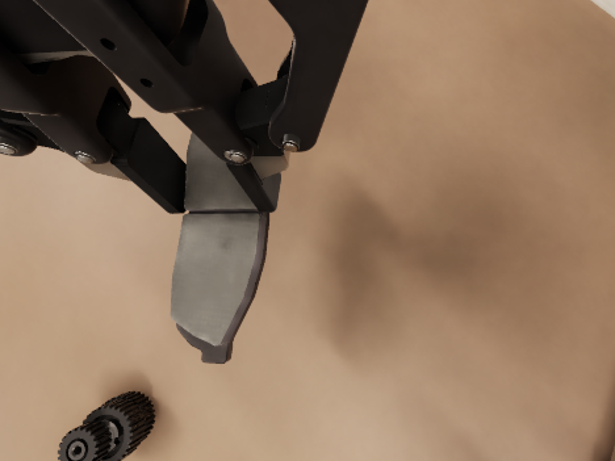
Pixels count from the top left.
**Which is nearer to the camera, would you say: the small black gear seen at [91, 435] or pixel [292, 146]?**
Pixel [292, 146]

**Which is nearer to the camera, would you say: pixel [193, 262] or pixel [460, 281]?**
Pixel [193, 262]

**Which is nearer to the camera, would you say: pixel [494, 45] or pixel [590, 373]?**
Pixel [590, 373]

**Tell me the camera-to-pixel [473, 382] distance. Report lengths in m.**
0.17 m

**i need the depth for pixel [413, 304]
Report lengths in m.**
0.19 m

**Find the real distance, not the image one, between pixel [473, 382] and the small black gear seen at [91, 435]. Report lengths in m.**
0.22 m

